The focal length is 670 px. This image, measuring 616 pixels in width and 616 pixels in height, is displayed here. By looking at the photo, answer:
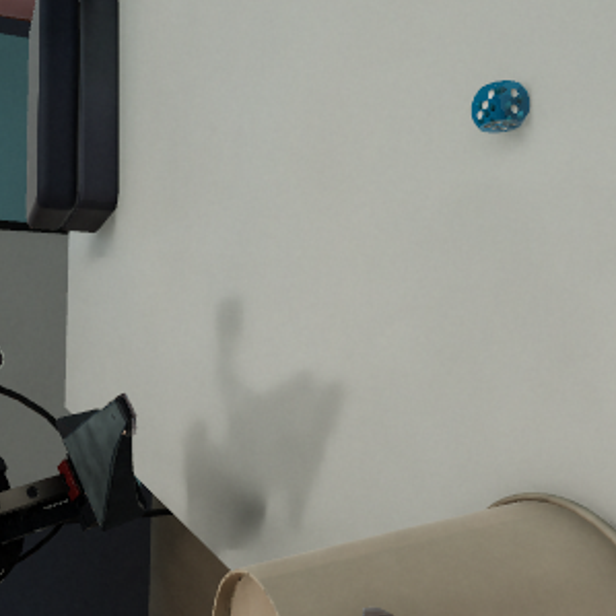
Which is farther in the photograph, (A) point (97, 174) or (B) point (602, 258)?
(A) point (97, 174)

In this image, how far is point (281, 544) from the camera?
0.348 meters

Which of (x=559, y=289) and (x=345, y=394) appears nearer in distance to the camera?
(x=559, y=289)

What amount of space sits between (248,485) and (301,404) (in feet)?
0.278

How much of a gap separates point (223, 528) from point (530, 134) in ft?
1.015

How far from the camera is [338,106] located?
0.311m

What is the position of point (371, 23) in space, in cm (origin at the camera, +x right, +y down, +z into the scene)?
(2.6, -12.0, 28.9)

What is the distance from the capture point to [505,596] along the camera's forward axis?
6.18 inches

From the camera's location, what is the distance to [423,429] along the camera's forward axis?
0.250m

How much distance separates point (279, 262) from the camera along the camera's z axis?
0.361m

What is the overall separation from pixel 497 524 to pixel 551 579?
0.020 meters

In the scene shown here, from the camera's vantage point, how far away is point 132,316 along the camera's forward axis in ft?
2.137

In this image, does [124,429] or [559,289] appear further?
[124,429]

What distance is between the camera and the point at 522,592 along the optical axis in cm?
15.9

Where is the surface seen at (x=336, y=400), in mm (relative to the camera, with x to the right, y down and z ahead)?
(12, 42, 304)

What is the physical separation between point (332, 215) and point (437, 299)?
3.36 inches

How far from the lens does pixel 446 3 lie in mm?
248

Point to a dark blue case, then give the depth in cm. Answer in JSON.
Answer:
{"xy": [60, 93], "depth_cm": 70.5}

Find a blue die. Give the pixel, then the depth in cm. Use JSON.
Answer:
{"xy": [509, 97], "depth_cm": 20.7}
